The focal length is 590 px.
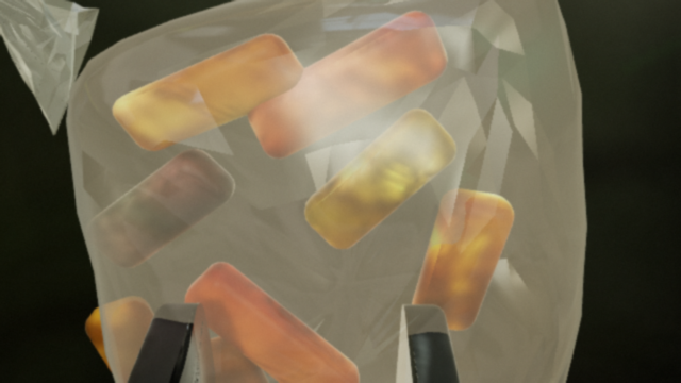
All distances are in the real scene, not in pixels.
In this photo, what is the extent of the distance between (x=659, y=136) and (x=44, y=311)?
194mm

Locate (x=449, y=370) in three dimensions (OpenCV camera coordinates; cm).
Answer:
(1.5, 2.5, 8.3)

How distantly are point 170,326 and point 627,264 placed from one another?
5.61 inches

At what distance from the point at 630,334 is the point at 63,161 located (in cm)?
18.2

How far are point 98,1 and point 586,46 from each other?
12.8 cm

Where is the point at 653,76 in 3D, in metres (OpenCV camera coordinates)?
(0.083, -0.031, 0.157)

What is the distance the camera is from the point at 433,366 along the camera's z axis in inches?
3.30

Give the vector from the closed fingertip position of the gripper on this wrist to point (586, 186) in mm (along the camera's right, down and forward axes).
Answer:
(77, -27, 67)

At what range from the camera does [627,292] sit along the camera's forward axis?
18.2 cm

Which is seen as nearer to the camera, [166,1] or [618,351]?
[166,1]

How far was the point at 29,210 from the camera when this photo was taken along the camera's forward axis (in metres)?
0.178

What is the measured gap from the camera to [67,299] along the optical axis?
0.624 ft

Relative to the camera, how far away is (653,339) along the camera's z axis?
188 mm

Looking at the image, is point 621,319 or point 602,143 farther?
point 621,319

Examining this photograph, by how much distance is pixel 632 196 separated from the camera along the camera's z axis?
0.170 metres

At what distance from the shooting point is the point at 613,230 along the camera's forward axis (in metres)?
0.174

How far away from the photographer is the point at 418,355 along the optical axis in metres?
0.086

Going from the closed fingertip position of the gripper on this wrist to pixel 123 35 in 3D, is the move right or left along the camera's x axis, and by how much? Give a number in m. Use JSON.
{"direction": "left", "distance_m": 0.051}

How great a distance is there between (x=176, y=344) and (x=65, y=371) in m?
0.139

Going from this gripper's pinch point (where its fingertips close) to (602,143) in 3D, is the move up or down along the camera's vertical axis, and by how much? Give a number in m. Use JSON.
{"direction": "up", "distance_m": 0.039}

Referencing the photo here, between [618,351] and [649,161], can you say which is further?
[618,351]

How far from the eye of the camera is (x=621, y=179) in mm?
168

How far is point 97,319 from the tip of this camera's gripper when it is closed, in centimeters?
3.8

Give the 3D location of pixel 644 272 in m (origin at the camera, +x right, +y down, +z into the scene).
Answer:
(0.092, 0.025, 0.179)

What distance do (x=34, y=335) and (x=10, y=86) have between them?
0.084m
